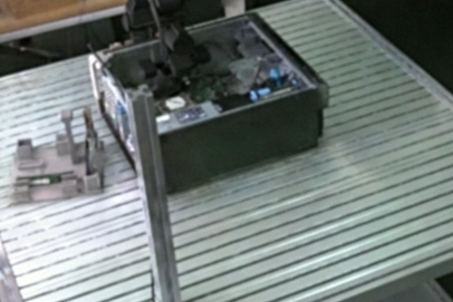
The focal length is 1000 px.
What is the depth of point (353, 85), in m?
2.65
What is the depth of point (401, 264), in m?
2.05
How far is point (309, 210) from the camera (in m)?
2.22
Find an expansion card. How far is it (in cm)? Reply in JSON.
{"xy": [89, 153], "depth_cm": 231.0}
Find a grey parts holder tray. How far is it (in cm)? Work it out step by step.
Pixel: (47, 164)
Endpoints: (13, 160), (103, 149)
Span in the image = sqrt((103 - 13)**2 + (160 - 149)**2) = 91 px
True span ~ 21.8 cm
Depth = focal length * true span / span in the image = 1000 * 21.8 / 91 = 239.6 cm
